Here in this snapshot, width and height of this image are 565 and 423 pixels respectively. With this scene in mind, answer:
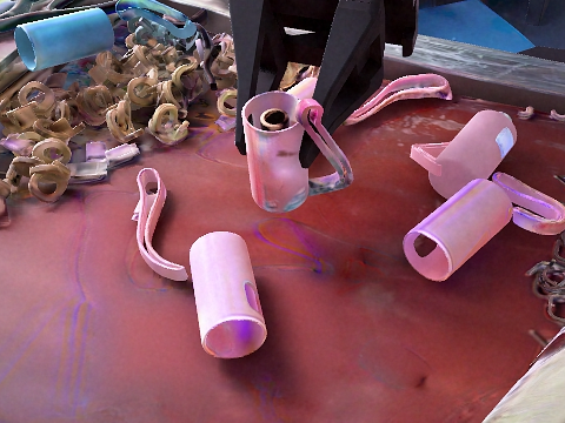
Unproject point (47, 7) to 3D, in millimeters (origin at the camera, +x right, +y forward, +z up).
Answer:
(-172, 506, 149)

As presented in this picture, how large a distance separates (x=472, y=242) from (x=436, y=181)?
0.207ft

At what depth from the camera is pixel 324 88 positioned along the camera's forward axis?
33.4 cm

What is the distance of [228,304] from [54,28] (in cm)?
24.9

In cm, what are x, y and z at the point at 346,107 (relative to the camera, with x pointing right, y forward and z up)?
(3.4, 36.5, 5.5)

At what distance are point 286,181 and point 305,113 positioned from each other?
0.148 ft

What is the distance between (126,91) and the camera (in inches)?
19.41

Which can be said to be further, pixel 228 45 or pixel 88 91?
pixel 228 45

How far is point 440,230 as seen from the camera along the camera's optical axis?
35.5 cm

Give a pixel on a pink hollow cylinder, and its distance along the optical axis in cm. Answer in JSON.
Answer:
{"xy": [271, 155], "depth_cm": 33.7}

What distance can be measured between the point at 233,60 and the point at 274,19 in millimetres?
135

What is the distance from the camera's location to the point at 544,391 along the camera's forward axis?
0.202 meters

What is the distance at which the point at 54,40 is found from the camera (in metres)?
0.458

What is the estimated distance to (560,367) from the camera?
211 mm

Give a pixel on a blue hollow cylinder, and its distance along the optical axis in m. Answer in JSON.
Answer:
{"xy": [93, 25], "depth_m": 0.475}

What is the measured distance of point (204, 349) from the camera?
328 mm

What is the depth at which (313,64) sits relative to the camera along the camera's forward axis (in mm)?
400

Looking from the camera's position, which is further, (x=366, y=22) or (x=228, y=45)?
(x=228, y=45)
